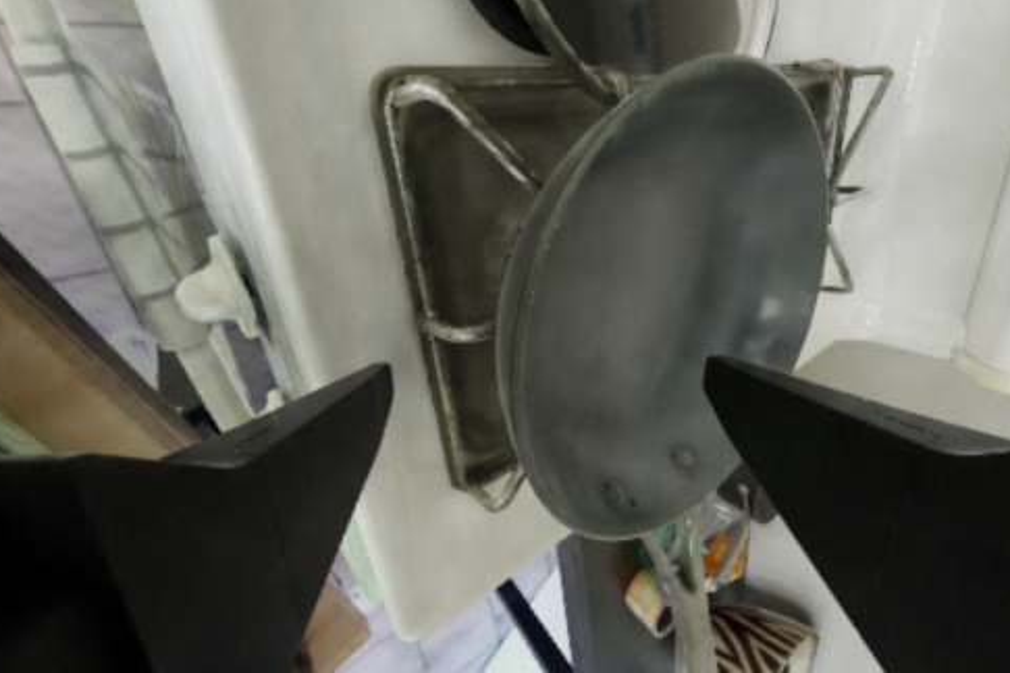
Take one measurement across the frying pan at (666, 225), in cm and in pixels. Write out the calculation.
Actual span ~ 19.9 cm
Edges: (593, 537), (725, 52)
Apparent span = sqrt((725 - 593)**2 + (537 - 52)**2) = 503 px
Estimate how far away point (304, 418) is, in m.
0.071
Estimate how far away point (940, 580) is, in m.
0.055
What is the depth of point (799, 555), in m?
0.857
